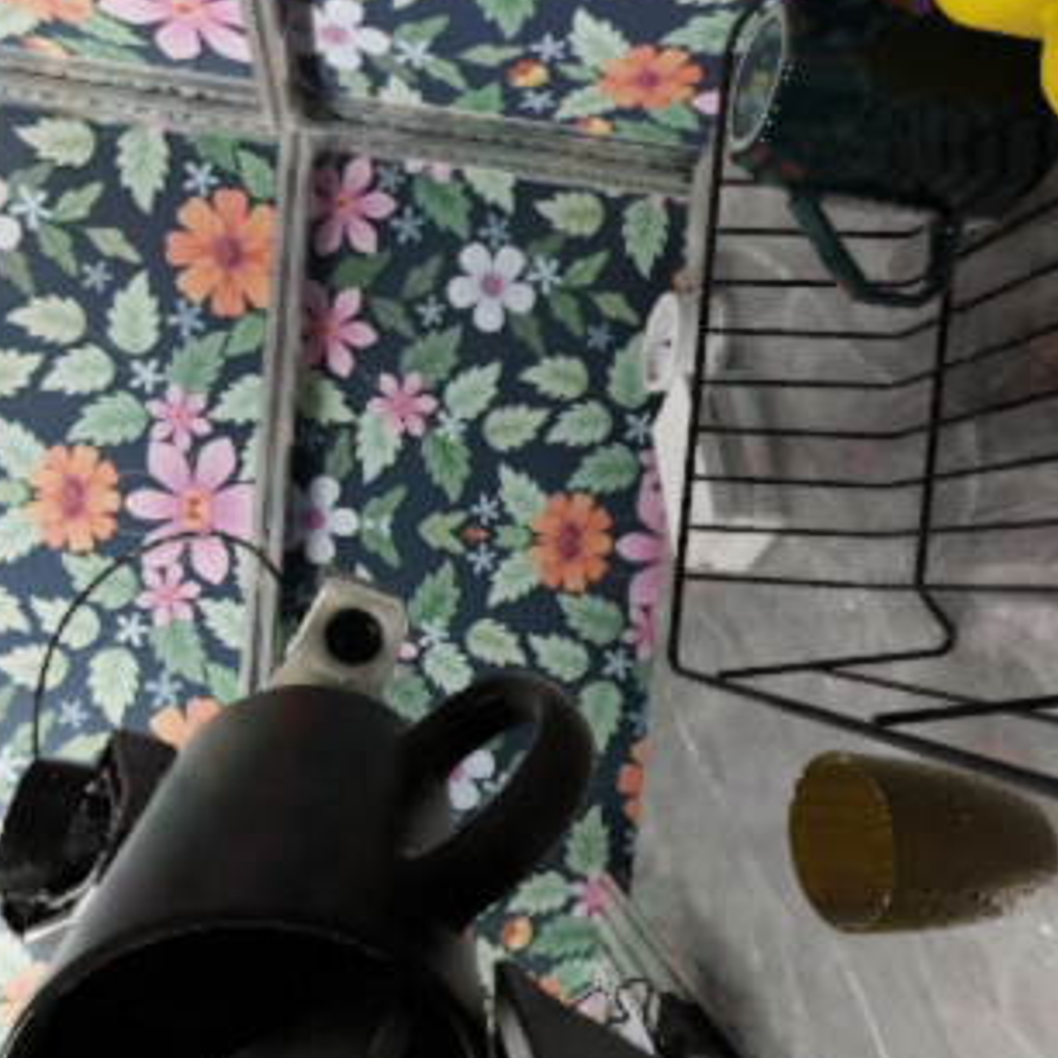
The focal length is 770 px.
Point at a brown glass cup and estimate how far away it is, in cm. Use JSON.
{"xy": [987, 841], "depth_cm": 29.5}
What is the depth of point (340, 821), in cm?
14.5
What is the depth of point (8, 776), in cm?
77.7
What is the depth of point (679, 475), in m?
0.582
